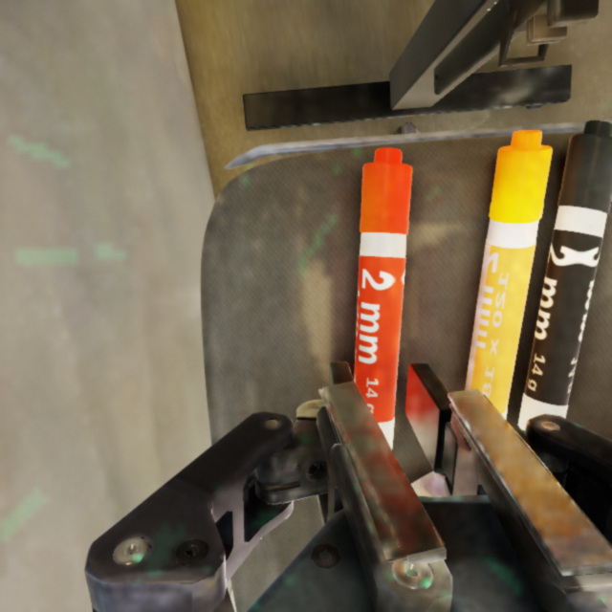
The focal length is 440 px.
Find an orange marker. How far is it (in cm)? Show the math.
Location: (517, 241)
Endpoints: (476, 311), (522, 319)
Size in the image = sqrt((522 - 476)^2 + (319 - 311)^2) = 47 px
Real size ≈ 1.7 cm
Depth = focal length * real size / size in the image = 440 * 1.7 / 47 = 15.9 cm
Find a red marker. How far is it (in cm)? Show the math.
Location: (376, 299)
Endpoints: (357, 297), (402, 299)
Size in the image = sqrt((402 - 357)^2 + (299 - 297)^2) = 45 px
Real size ≈ 1.7 cm
Depth = focal length * real size / size in the image = 440 * 1.7 / 45 = 16.6 cm
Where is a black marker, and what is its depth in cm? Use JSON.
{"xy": [589, 173], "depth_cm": 15.3}
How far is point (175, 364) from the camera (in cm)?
51.1
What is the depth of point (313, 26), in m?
0.84
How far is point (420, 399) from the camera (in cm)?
15.2
